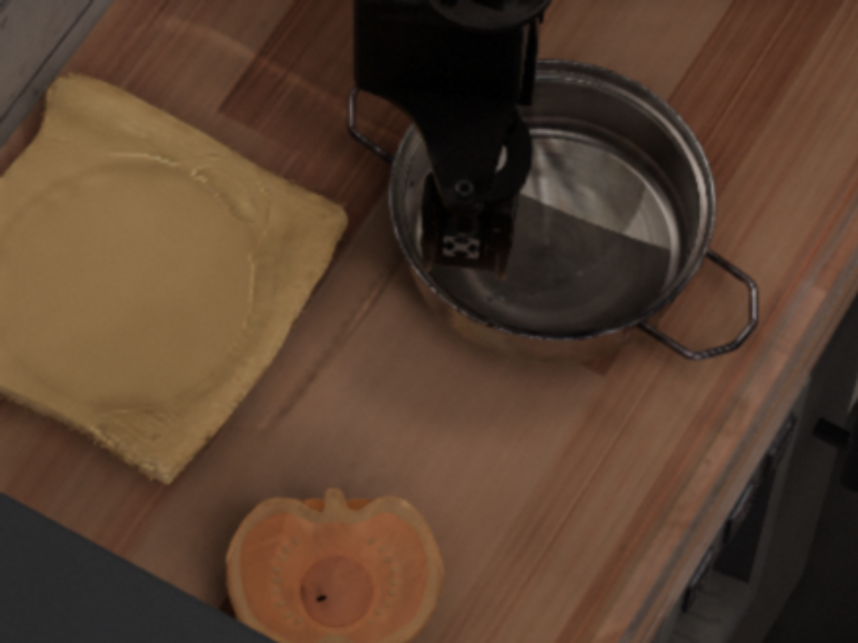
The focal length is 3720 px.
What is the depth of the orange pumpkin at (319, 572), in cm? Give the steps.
Actual span ≈ 6.2 cm
Edge pixels: (226, 558), (441, 591)
Apparent span = √((441 − 226)² + (591 − 558)²) = 218 px
Depth = focal length × actual span ÷ apparent span = 3720 × 6.2 ÷ 218 = 105.8 cm
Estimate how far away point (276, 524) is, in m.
1.070
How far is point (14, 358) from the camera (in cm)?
111.8
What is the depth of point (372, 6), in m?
1.004
